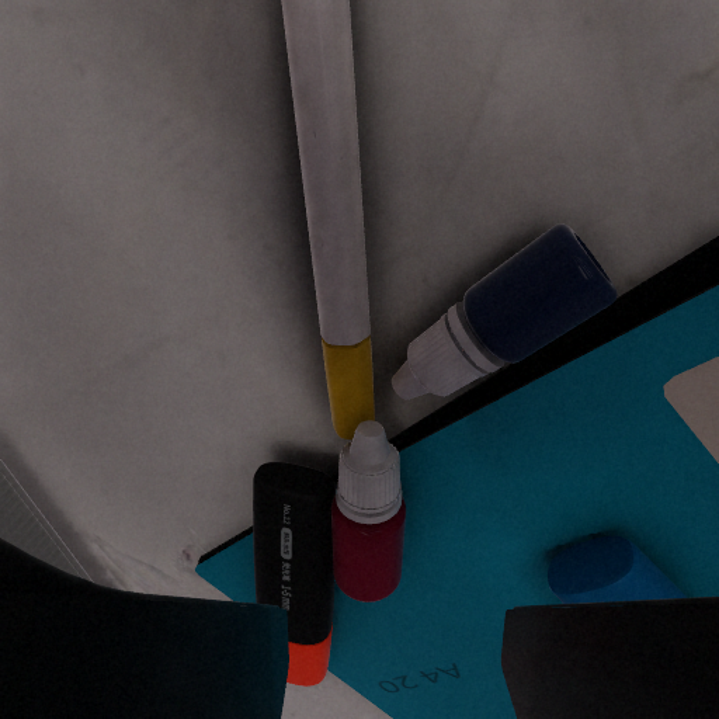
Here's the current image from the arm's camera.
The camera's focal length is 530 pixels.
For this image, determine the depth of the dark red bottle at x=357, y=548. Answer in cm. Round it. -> It's about 15 cm away.
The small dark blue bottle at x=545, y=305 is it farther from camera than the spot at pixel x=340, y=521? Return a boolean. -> false
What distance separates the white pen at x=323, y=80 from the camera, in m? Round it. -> The depth is 0.10 m.
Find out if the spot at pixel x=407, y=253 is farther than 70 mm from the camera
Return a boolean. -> true
